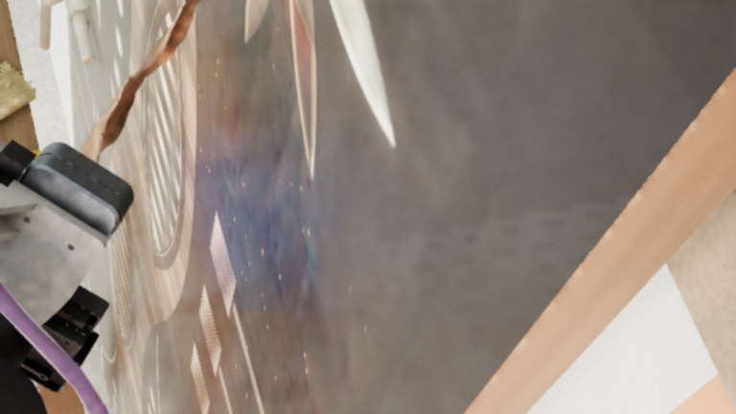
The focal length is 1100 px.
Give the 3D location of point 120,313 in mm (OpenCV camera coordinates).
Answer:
(-373, 161, 1658)

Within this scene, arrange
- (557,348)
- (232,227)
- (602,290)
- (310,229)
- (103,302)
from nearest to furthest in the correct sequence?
(602,290)
(557,348)
(103,302)
(310,229)
(232,227)

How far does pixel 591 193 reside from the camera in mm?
293

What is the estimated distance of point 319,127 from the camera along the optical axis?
520 mm

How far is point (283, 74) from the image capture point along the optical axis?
566 mm

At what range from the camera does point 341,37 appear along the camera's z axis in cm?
46.8

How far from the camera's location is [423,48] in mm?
386

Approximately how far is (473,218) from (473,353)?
0.051 meters

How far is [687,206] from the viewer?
29.2 centimetres

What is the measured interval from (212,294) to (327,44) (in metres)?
0.422

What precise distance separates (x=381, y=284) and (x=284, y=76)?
0.479ft

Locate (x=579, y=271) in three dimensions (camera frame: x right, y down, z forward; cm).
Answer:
(6.0, 1.8, 31.1)

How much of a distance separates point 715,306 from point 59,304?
262 millimetres

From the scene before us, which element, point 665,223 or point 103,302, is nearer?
point 665,223

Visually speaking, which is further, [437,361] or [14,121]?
[14,121]

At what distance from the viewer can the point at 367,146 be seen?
1.507 feet

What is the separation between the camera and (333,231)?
20.76 inches
